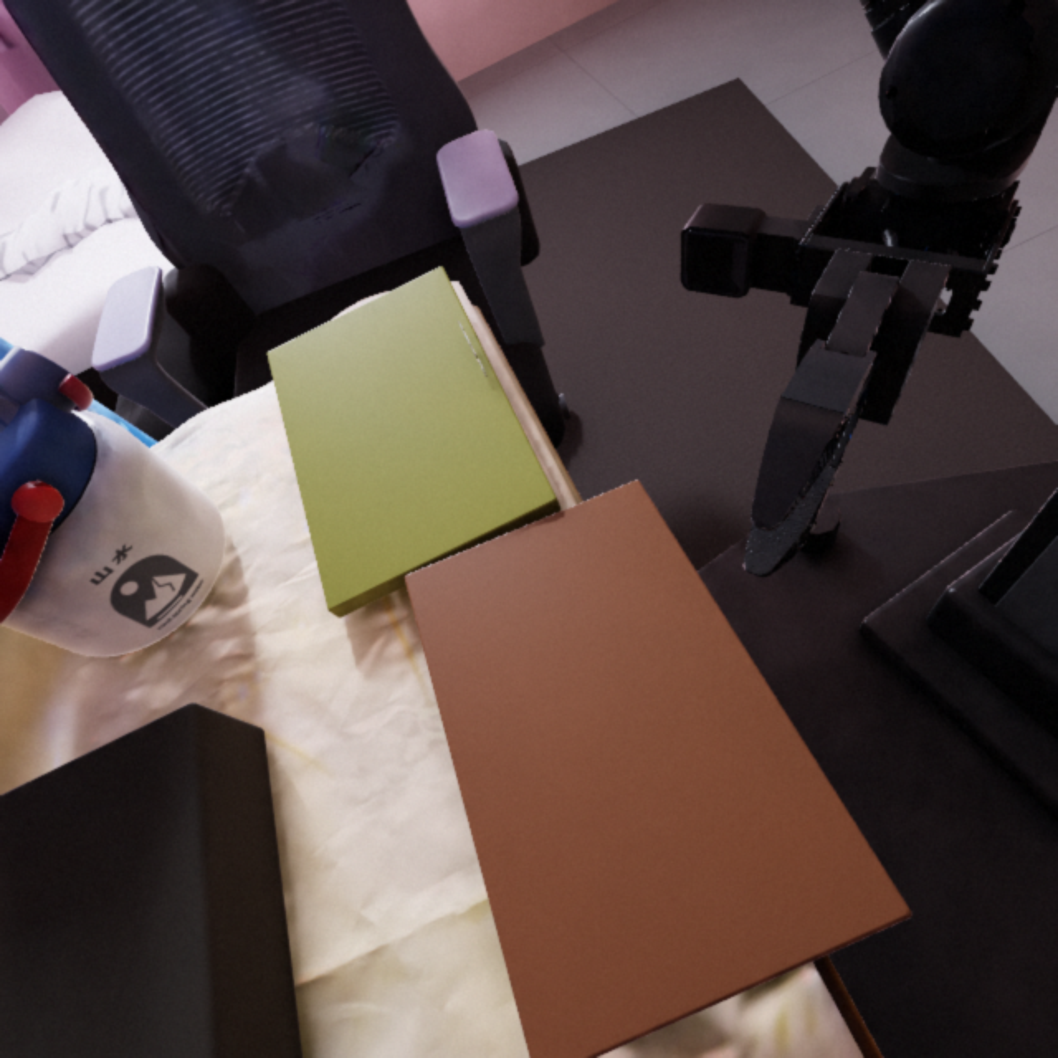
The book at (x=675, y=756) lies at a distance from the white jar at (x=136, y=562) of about 27 cm.
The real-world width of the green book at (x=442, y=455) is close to 13 cm.
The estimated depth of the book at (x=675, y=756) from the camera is 24 cm.
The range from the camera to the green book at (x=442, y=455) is 35 cm.
